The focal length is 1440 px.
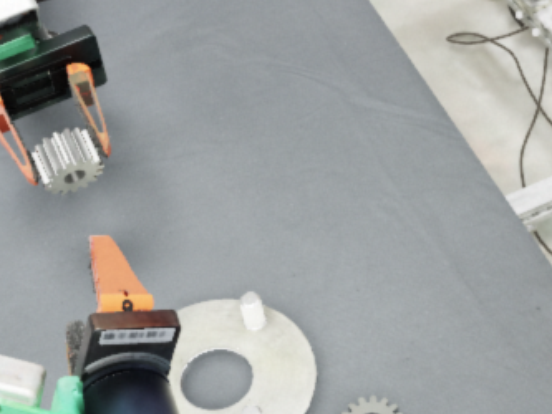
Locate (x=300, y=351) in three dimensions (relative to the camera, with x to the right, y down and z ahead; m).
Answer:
(0.017, 0.100, 0.989)

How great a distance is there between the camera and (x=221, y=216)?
1091 millimetres

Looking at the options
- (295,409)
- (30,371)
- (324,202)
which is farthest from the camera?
(324,202)

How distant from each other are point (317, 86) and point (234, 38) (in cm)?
9.8

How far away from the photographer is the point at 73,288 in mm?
1062

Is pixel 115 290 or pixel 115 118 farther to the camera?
pixel 115 118

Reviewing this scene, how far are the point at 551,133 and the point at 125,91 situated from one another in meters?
1.262

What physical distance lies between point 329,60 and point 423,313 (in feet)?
0.901

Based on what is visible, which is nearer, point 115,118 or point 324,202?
point 324,202

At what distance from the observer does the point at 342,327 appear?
1008 millimetres

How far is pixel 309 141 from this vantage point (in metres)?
1.131

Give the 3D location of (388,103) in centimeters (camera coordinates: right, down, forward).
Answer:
(9.0, -8.3, 114.8)

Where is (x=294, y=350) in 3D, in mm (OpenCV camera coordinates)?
(13, 99, 990)

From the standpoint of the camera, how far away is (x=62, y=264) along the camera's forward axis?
1080 mm

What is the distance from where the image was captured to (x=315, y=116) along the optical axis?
3.768ft

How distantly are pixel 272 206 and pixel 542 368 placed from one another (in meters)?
0.246

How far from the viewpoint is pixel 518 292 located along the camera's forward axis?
1009 millimetres

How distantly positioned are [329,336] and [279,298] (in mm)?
51

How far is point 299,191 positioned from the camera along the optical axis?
1.098 metres

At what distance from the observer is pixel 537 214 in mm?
2061

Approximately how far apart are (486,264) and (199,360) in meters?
0.215

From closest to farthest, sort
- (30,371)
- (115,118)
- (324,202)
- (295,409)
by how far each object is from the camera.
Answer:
(30,371) → (295,409) → (324,202) → (115,118)

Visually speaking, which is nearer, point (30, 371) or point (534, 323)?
point (30, 371)
